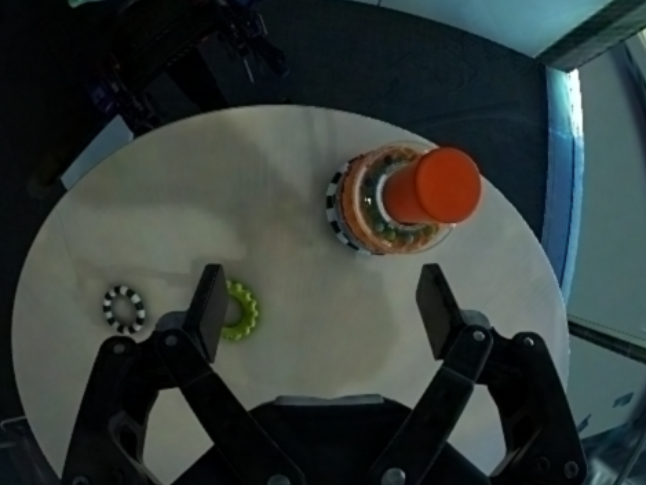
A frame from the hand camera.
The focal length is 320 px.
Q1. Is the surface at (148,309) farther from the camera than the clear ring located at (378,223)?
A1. Yes.

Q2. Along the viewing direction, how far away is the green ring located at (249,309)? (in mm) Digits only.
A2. 336

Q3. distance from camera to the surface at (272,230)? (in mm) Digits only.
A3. 343

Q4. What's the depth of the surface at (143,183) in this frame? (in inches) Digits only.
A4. 13.0

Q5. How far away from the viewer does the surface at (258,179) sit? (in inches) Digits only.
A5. 13.3

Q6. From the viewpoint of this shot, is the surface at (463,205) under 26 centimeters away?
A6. Yes.

